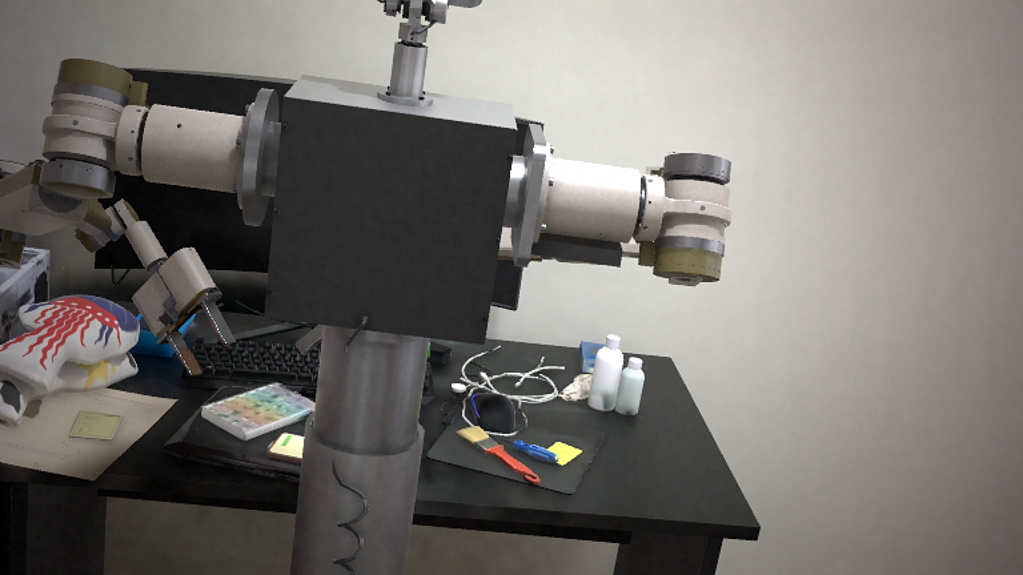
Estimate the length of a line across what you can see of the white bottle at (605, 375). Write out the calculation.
Actual size: about 14.2 cm
Edge pixels: (600, 409), (613, 335)
Size in pixels = sqrt((613 - 600)^2 + (409 - 335)^2) = 75 px
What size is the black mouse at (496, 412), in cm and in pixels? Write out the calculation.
Actual size: about 7.4 cm
Edge pixels: (473, 412), (515, 412)
Size in pixels = 515 - 473 = 42 px
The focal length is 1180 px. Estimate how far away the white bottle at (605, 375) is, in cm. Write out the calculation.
Depth = focal length * actual size / size in pixels = 1180 * 14.2 / 75 = 223.4 cm
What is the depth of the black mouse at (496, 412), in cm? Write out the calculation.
Depth = focal length * actual size / size in pixels = 1180 * 7.4 / 42 = 207.9 cm
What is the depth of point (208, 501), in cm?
239.5
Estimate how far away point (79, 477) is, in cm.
169.5
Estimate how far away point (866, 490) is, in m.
2.72
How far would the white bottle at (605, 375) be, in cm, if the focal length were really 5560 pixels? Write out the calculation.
Depth = focal length * actual size / size in pixels = 5560 * 14.2 / 75 = 1052.7 cm
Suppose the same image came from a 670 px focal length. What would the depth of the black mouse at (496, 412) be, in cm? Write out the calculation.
Depth = focal length * actual size / size in pixels = 670 * 7.4 / 42 = 118.0 cm
